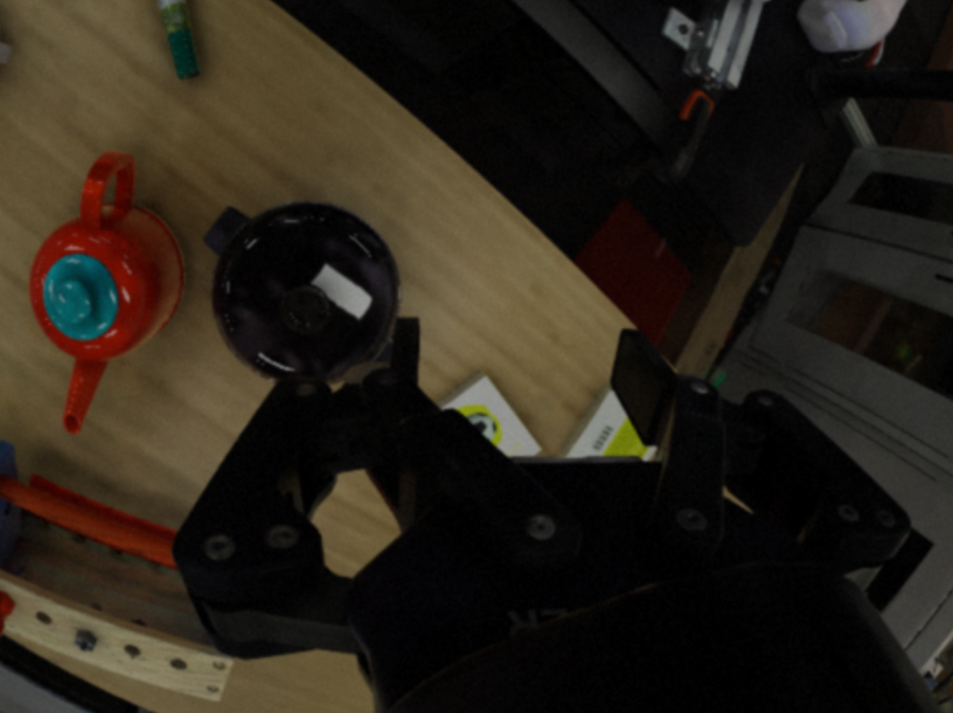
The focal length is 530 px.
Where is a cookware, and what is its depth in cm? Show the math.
Position in the image: (273, 315)
Endpoints: (211, 292), (402, 292)
Size in pixels = 402 - 211 = 191 px
Actual size ~ 12.6 cm
Distance = focal length * actual size / size in pixels = 530 * 12.6 / 191 = 35.0 cm
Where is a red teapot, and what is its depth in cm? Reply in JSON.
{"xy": [147, 271], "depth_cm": 29.9}
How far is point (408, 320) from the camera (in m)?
0.16
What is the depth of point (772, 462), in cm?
12.4
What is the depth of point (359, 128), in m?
0.37
